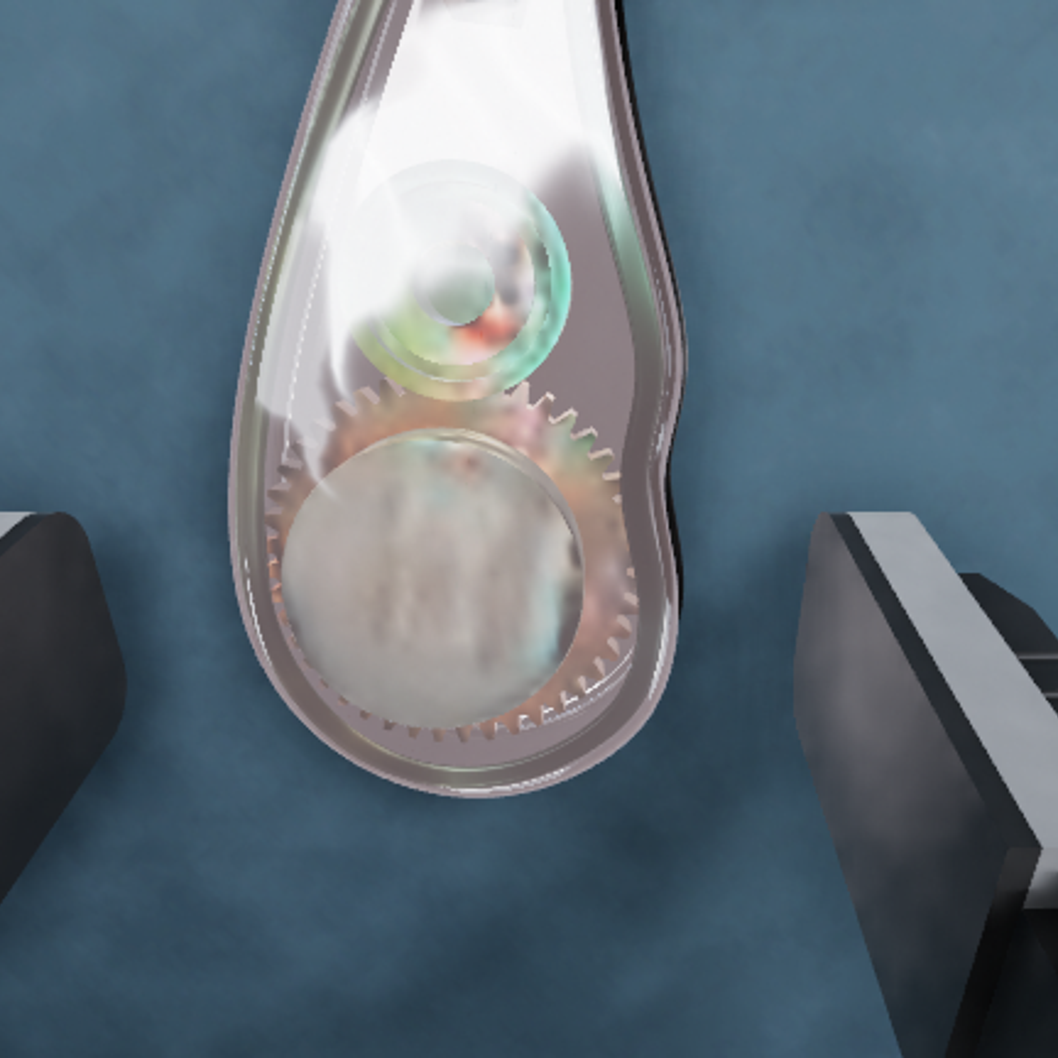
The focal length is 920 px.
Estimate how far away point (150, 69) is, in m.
0.083
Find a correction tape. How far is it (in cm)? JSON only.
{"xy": [478, 491], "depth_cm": 7.7}
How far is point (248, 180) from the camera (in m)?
0.086
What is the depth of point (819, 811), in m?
0.101
